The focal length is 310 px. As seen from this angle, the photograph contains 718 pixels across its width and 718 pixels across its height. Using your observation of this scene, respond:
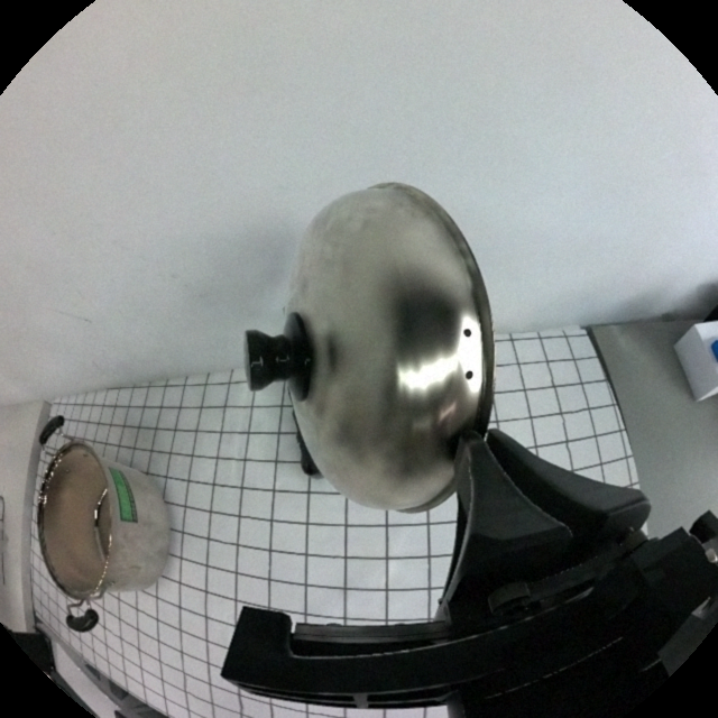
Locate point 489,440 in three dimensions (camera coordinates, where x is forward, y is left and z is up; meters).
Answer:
(0.107, -0.050, -0.031)

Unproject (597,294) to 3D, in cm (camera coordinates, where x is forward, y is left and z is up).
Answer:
(34.6, -34.7, 9.4)

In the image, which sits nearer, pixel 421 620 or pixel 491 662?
pixel 491 662

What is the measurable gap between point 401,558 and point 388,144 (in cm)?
39.9

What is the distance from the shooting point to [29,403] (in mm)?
548

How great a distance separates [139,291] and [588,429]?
59.0 cm

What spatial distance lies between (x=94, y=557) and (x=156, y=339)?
1.299 ft

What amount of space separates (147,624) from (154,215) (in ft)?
1.81

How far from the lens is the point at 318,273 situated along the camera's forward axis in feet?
0.49

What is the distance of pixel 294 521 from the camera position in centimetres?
33.2

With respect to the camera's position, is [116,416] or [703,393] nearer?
[703,393]

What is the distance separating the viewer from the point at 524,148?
186 mm

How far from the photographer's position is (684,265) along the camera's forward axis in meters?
0.27

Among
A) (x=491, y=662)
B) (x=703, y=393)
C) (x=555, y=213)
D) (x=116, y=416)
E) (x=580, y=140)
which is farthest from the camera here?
(x=116, y=416)

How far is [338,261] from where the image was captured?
134 millimetres

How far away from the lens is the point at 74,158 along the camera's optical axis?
0.14 m

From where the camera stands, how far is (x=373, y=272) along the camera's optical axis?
11.6 cm
